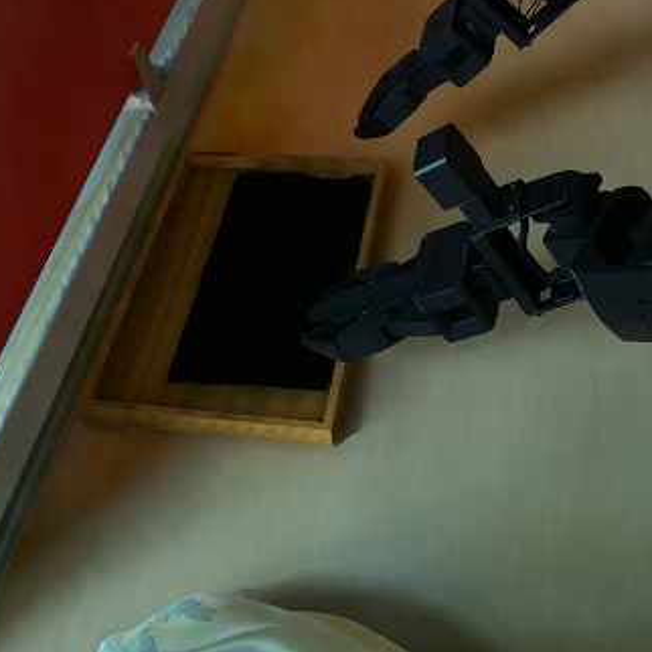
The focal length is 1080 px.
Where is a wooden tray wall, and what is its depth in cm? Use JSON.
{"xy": [150, 416], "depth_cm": 100.3}
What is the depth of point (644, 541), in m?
0.87
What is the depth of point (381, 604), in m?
0.86
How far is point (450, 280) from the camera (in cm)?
83.3
